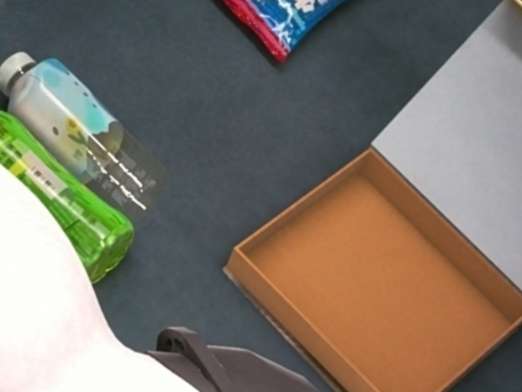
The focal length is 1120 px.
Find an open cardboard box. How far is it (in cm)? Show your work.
Position in the image: (427, 309)
Edge pixels: (298, 201), (461, 378)
Apparent size = sqrt((461 - 298)^2 + (378 - 201)^2) = 241 px
True size: about 20.5 cm
Distance from the camera = focal length * true size / apparent size = 1120 * 20.5 / 241 = 95.3 cm
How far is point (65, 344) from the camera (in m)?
0.381
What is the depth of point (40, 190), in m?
0.922
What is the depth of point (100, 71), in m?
1.056
